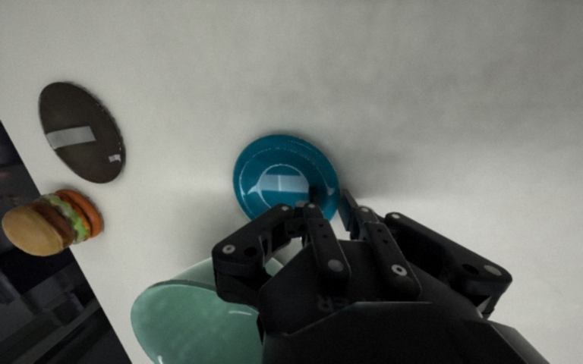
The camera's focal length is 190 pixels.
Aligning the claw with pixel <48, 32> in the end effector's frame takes 275 mm to the left and 147 mm up.
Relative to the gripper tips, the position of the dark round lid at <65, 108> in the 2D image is higher.
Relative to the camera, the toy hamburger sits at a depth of 222 mm.
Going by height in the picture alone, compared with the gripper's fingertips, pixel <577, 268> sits lower.
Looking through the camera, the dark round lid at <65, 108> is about 199 mm away.
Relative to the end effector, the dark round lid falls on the left.
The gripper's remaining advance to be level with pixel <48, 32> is 57 mm.
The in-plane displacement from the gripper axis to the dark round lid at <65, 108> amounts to 274 mm to the left and 77 mm up.
